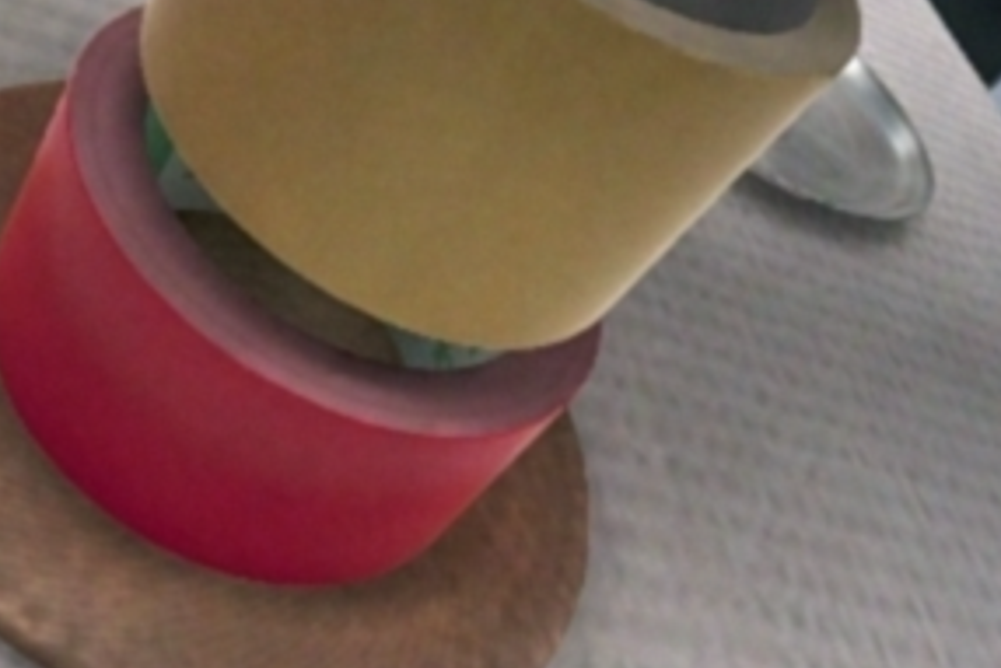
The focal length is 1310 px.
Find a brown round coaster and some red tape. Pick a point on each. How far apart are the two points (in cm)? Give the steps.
Brown round coaster: pixel (201, 666), depth ≈ 20.5 cm
Red tape: pixel (320, 449), depth ≈ 19.3 cm
Gap in the image plane ≈ 4.0 cm
Depth gap = 20.5 − 19.3 = 1.2 cm
Total distance = √(gap in the image plane² + depth gap²) = √(4.0² + 1.2²) = 4.2 cm
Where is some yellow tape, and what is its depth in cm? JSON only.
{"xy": [565, 12], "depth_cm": 14.9}
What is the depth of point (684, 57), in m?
0.153
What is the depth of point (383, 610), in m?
0.229
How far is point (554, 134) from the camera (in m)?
0.161
